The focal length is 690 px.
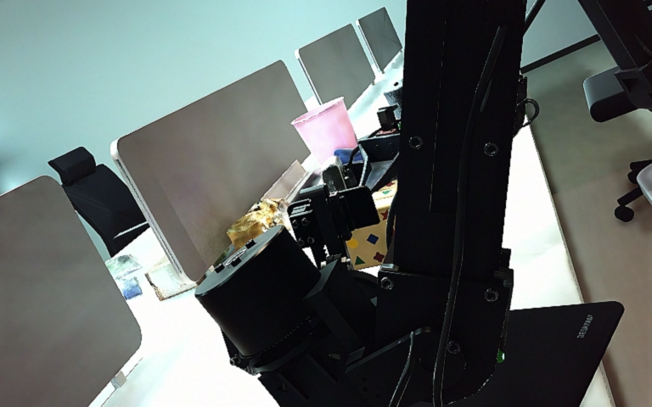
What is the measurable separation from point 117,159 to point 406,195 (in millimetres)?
1074

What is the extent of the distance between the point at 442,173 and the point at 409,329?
0.079m

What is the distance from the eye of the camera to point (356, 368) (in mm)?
335

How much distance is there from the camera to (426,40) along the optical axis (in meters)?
0.281

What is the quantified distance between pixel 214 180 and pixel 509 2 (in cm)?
137.3

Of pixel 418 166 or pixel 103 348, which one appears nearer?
pixel 418 166

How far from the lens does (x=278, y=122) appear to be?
6.969 feet

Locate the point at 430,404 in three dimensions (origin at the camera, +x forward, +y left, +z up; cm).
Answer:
(62.0, -9.4, -18.1)

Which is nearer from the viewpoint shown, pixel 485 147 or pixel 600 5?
pixel 485 147

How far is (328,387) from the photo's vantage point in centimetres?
36.4

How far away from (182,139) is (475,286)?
4.237 ft

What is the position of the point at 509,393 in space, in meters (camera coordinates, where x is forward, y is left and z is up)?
(0.580, -0.155, -0.160)

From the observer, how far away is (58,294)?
1.015 meters

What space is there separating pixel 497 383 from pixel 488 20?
1.343ft

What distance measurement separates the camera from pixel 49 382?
0.943 metres

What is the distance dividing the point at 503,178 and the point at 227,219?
4.341 feet

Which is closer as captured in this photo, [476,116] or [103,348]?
[476,116]

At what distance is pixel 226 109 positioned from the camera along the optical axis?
1804 mm

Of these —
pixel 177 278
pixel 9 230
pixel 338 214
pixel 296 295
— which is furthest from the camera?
pixel 177 278

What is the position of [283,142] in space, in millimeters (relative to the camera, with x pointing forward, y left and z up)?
(2093, 130, 184)

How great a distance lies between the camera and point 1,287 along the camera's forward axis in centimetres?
92.3

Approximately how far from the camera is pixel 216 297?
1.131 feet

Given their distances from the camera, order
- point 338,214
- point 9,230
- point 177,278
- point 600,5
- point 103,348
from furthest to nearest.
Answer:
point 177,278
point 103,348
point 9,230
point 600,5
point 338,214
